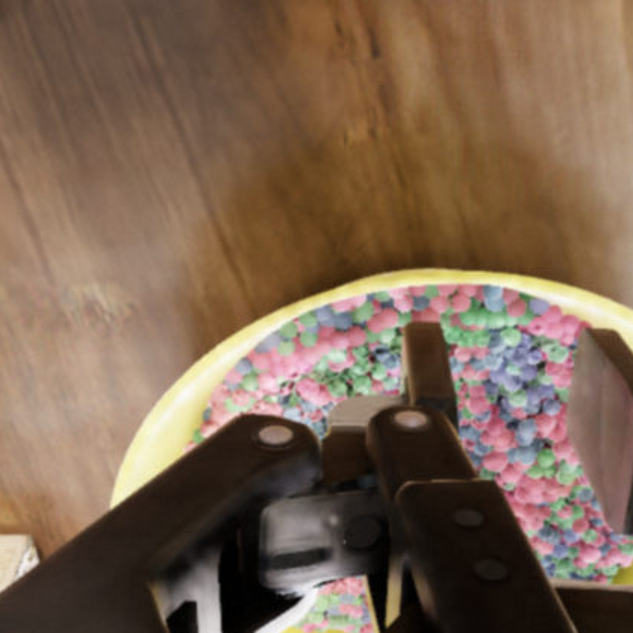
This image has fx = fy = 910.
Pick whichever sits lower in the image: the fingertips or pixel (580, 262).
The fingertips.

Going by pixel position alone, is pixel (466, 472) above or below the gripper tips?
Below.

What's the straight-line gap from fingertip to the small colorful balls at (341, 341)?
7.9 centimetres.

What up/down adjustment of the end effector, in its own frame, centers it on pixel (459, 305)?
Down by 1.3 centimetres.

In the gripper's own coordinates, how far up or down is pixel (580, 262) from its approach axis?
Down by 1.4 centimetres.

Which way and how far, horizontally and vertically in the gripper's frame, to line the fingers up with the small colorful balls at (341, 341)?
Left by 3.2 centimetres / down by 2.4 centimetres.

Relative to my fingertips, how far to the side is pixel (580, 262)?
Right by 4.0 centimetres.

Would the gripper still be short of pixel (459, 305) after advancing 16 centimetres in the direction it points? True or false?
False.

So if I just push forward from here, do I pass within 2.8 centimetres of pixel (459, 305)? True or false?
True.

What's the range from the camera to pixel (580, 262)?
27.3 centimetres.

